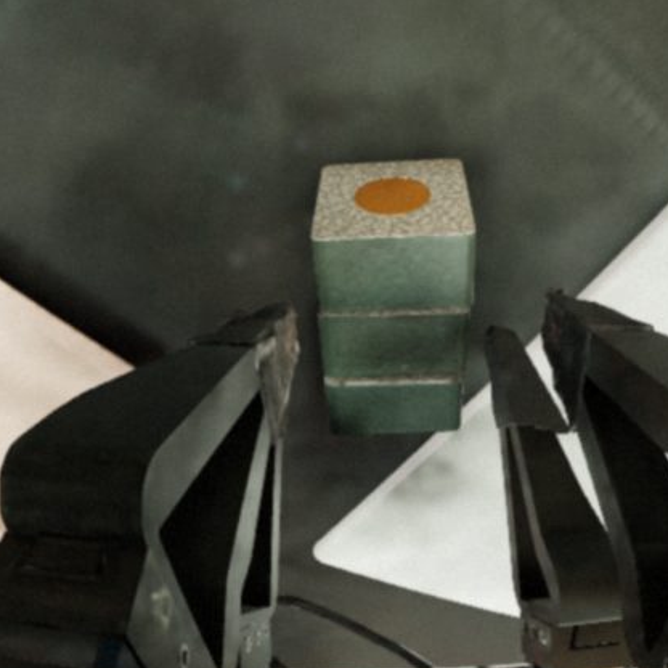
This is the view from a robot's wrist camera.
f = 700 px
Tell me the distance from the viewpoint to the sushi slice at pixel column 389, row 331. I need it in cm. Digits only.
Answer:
16.8
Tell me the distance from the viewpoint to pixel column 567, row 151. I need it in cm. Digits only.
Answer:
17.3
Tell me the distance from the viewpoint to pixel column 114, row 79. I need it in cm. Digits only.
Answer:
16.6
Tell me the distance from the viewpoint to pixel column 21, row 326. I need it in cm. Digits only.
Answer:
21.6
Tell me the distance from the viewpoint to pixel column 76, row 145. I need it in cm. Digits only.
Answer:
17.9
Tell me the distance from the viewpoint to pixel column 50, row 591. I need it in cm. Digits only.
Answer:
7.1
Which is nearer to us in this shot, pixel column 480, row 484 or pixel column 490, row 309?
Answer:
pixel column 490, row 309
